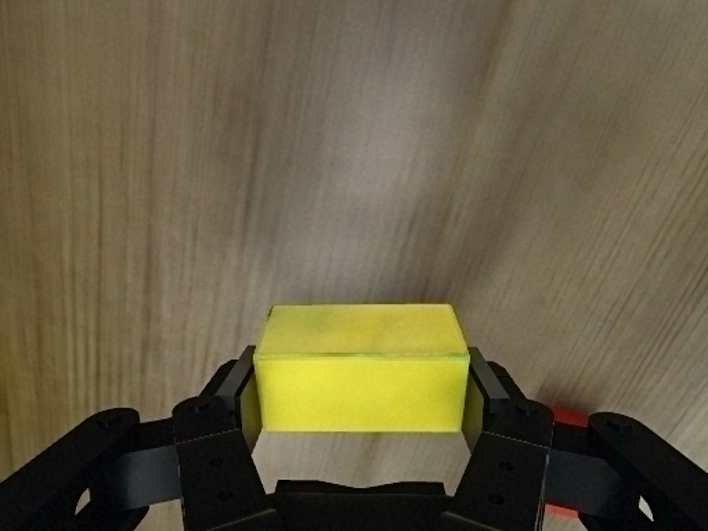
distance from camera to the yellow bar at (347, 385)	0.13 m
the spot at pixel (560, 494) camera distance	0.10 m
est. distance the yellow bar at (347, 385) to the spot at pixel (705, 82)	0.15 m
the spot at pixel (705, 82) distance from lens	0.14 m
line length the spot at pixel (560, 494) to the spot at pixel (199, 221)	0.14 m
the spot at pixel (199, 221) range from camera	0.16 m
